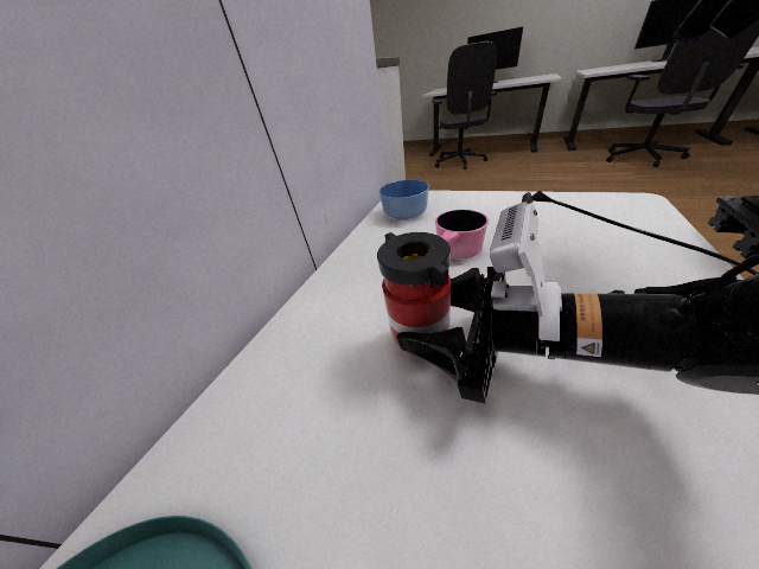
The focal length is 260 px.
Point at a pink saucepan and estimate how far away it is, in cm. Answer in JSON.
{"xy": [457, 222], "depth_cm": 48.4}
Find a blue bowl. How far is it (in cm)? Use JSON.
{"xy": [402, 192], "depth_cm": 64.2}
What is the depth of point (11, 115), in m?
0.169
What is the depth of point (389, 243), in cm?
25.7
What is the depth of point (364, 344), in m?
0.332
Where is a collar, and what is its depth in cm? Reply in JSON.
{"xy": [396, 269], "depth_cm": 22.2}
